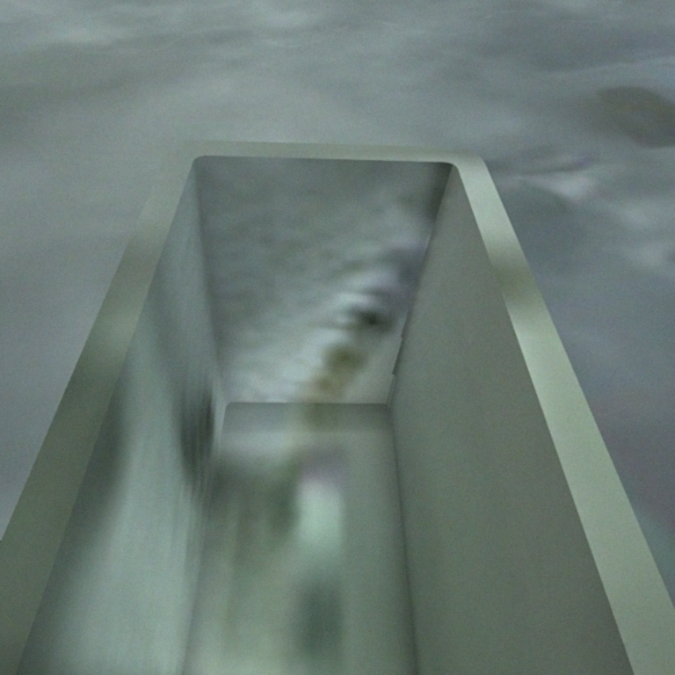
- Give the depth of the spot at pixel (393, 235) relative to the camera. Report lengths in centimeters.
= 11.2
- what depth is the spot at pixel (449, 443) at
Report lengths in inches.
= 3.6
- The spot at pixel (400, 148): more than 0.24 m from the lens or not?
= No
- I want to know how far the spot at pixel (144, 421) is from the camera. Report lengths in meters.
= 0.075
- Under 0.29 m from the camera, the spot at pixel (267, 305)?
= Yes
